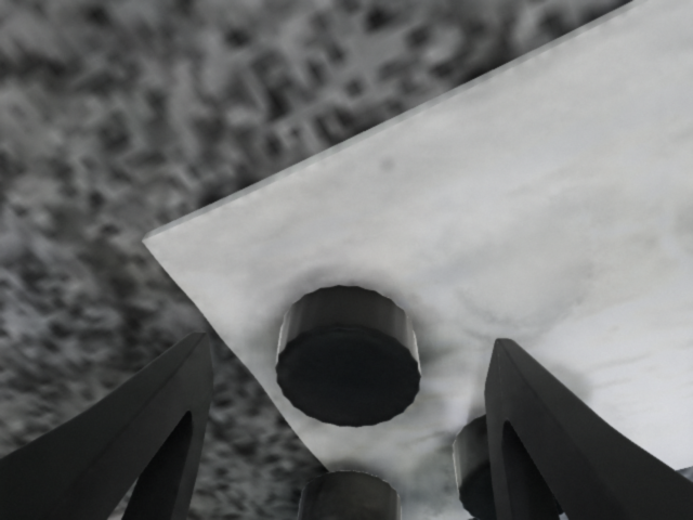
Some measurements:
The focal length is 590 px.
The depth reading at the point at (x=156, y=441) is 3.4 in.
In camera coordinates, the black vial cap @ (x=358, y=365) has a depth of 4.2 in.
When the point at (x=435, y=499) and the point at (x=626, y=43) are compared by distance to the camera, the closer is the point at (x=626, y=43).
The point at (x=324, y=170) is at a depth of 3.9 in.
